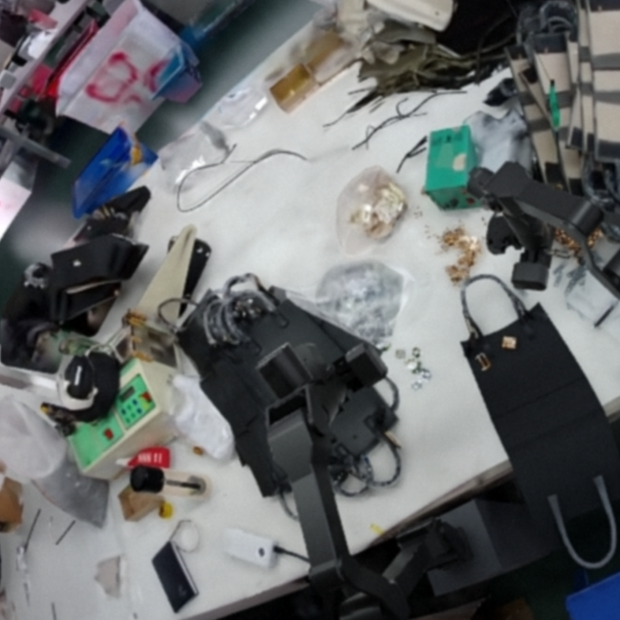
The black bag panel @ [557, 404] — depth (inches)? Number only. -> 34.4
Could you tell me how far apart the point at [559, 322] and the black bag panel @ [557, 404] really are (inches)? Number only. -> 6.1
For my depth test, please say which of the point at [516, 540] and the black phone @ [164, 561] is the farther object. -> black phone @ [164, 561]
Which is nearest the camera out of the green cream machine @ [120, 432] and the point at [482, 350]? -> point at [482, 350]
Which is farther from the spot the photo was taken from, the point at [85, 257] or the point at [536, 318]? -> point at [85, 257]
What is the depth value of the point at [600, 458] (inches)? Number only. -> 31.4
How far is the green cream machine @ [120, 432] located from the point at [600, 458] (inches)? Number only. -> 45.1
What's the spatial distance between the point at [85, 257] and the black phone @ [164, 561] (inches)? Number only. -> 38.5
